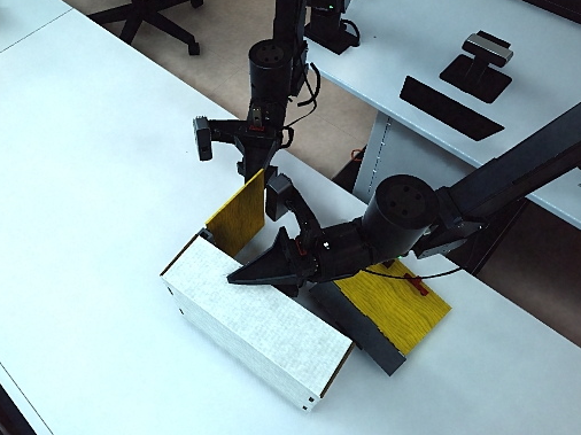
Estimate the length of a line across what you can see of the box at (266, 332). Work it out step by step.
Actual size ~ 21.0 cm
Edge pixels: (170, 263), (332, 380)
Size in the image = sqrt((332 - 170)**2 + (380 - 263)**2) = 200 px
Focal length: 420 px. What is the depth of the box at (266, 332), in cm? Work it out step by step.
Depth = focal length * actual size / size in the image = 420 * 21.0 / 200 = 44.1 cm
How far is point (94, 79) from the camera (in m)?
0.865
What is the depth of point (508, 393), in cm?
53.9
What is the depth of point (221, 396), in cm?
55.3
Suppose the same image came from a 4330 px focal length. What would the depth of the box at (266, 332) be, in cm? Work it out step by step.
Depth = focal length * actual size / size in the image = 4330 * 21.0 / 200 = 454.6 cm
